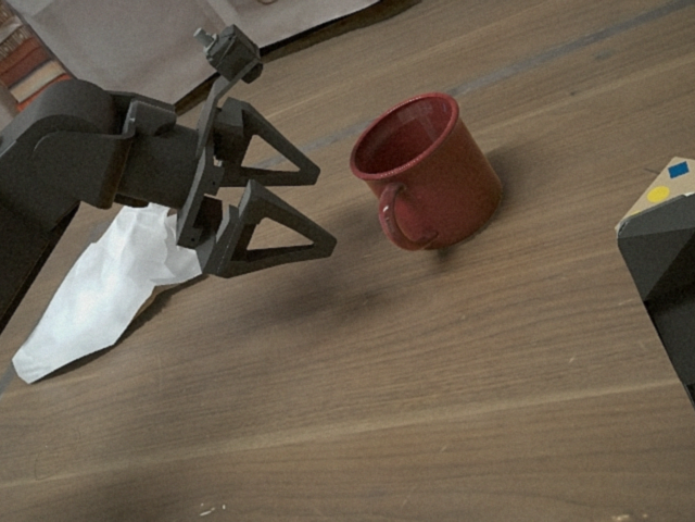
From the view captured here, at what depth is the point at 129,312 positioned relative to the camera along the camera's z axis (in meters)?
0.798

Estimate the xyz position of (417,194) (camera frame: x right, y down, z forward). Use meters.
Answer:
(0.048, -0.046, 0.596)

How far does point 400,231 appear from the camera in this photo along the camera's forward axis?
58.3 centimetres

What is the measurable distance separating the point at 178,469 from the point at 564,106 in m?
0.396

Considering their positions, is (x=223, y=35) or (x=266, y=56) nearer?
(x=223, y=35)

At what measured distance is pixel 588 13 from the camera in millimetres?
748

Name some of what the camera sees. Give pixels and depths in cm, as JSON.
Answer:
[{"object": "red cup", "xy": [422, 198], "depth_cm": 59.8}, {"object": "crumpled sheet", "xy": [76, 332], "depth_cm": 80.9}]

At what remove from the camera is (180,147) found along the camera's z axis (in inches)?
22.87

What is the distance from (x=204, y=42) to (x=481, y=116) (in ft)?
0.867

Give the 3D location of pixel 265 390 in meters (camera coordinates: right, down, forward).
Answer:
(-0.059, 0.094, 0.632)

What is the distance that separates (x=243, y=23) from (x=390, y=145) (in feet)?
1.538

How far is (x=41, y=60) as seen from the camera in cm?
113.8

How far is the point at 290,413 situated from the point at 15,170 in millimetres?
240

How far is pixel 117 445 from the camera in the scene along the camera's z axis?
0.690m

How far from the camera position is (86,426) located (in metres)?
0.736

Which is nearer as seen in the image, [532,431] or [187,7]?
[532,431]

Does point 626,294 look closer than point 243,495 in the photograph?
Yes

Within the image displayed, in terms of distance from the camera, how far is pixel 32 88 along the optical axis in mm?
1182
